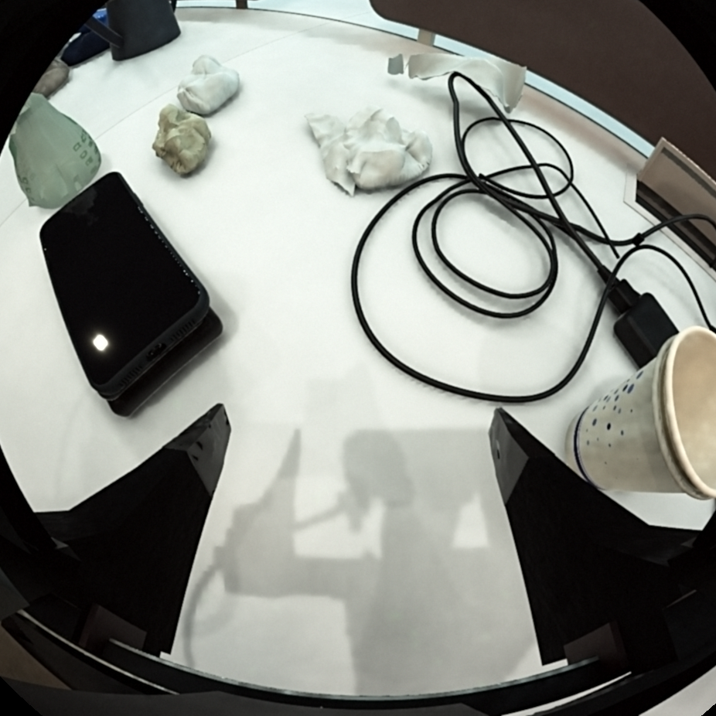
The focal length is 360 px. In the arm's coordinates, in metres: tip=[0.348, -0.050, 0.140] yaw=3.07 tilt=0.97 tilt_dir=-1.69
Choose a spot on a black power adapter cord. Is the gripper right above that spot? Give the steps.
Black power adapter cord: at (553, 270)
Spot straight below the gripper: (351, 448)
Offset right in the picture ~ 0.130 m
Offset up in the picture ~ 0.110 m
Picture right, in the arm's axes = (cos(yaw), sin(yaw)) = (cos(3.07), sin(3.07)) = (-0.997, 0.072)
Picture up, in the arm's axes = (-sin(yaw), cos(yaw)) = (-0.072, -0.997)
Move = offset right * picture right + offset up * picture up = 0.130 * (-0.997, 0.072) + 0.110 * (-0.072, -0.997) = (-0.138, -0.100) m
Target = tip + move = (0.348, -0.050) + (-0.138, -0.100) = (0.210, -0.150) m
Distance to move = sqrt((-0.138)**2 + (-0.100)**2) = 0.170 m
Lined up (within 0.02 m)? 0.170 >= 0.02, so no
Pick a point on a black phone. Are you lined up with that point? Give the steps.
Black phone: at (93, 275)
Spot straight below the gripper: (351, 448)
Offset right in the picture ~ -0.157 m
Offset up in the picture ~ 0.075 m
Picture right, in the arm's axes = (cos(yaw), sin(yaw)) = (cos(3.07), sin(3.07)) = (-0.997, 0.072)
Picture up, in the arm's axes = (-sin(yaw), cos(yaw)) = (-0.072, -0.997)
Move = offset right * picture right + offset up * picture up = -0.157 * (-0.997, 0.072) + 0.075 * (-0.072, -0.997) = (0.151, -0.086) m
Target = tip + move = (0.348, -0.050) + (0.151, -0.086) = (0.499, -0.136) m
Distance to move = sqrt(0.151**2 + (-0.086)**2) = 0.174 m
Lined up (within 0.02 m)? 0.174 >= 0.02, so no
